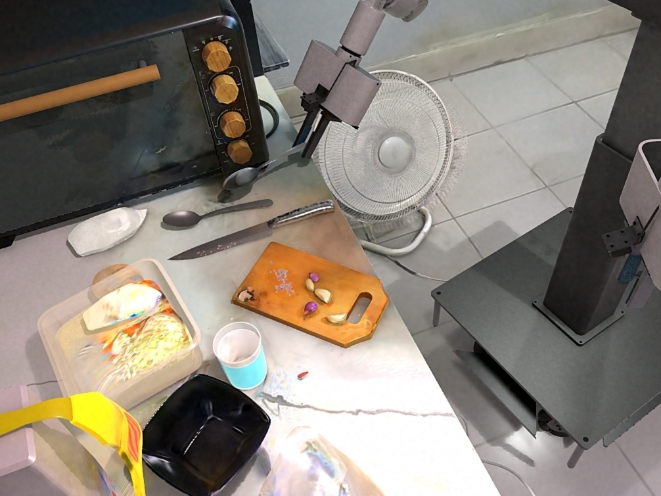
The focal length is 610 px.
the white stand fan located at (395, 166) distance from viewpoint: 197.2 centimeters
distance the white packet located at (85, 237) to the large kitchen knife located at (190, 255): 18.4 centimeters
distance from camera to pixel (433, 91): 202.5 centimeters
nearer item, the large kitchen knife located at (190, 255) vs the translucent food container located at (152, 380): The translucent food container
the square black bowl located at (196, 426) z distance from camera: 84.2 centimeters
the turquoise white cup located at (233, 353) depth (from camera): 90.3 centimeters
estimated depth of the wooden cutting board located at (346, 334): 92.0 centimeters
